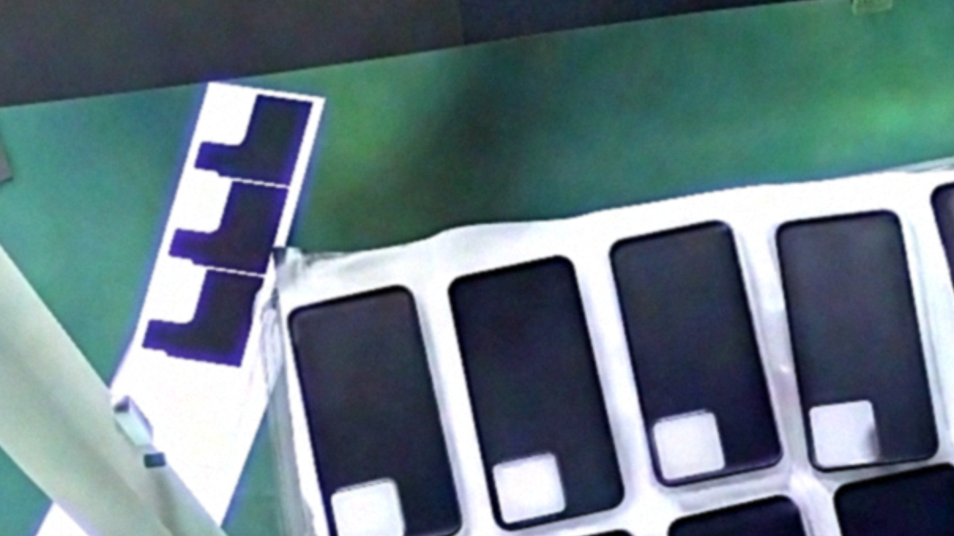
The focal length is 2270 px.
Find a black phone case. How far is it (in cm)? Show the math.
Location: (374, 415)
Endpoints: (309, 435), (438, 407)
Size in the image = √((438 - 309)² + (435 - 407)²) = 132 px
Actual size ≈ 8.1 cm
Distance = focal length × actual size / size in the image = 2270 × 8.1 / 132 = 139.3 cm
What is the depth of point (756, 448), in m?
1.375
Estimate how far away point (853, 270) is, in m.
1.415
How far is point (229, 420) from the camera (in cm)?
145.4
